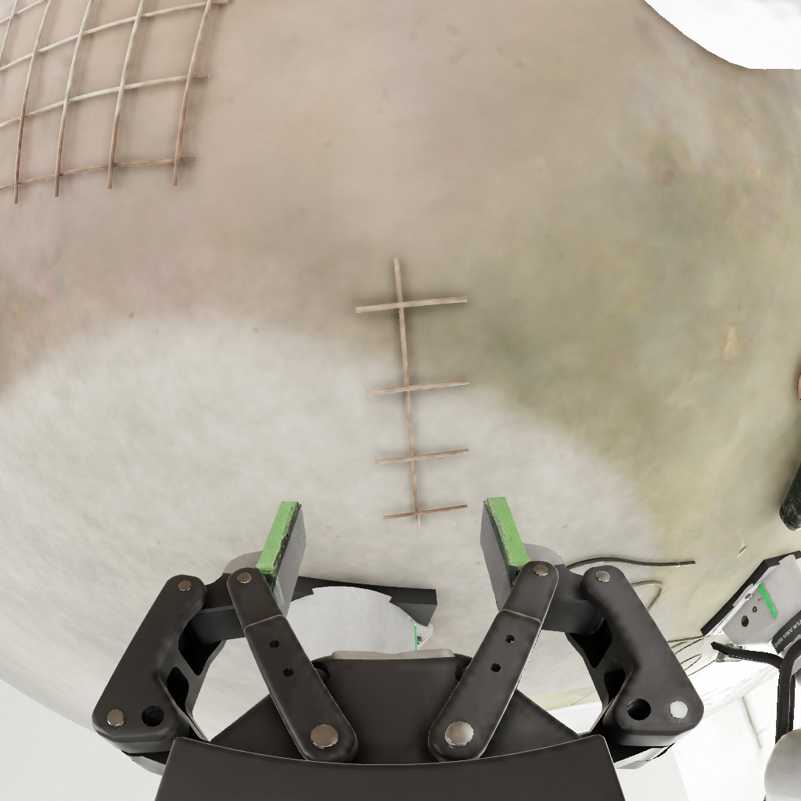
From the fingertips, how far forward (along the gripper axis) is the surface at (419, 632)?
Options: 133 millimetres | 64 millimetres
133 millimetres
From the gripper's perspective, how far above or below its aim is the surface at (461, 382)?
18 millimetres up
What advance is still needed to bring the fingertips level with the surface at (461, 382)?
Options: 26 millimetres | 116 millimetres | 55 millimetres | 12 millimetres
116 millimetres
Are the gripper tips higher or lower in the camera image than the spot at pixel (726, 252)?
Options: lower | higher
lower
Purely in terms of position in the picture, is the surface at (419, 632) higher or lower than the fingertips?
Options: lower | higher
lower
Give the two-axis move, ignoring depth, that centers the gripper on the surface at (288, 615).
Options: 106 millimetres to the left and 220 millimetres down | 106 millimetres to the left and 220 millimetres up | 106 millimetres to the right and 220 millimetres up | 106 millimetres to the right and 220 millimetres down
106 millimetres to the left and 220 millimetres down
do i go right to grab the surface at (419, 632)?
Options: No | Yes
Yes
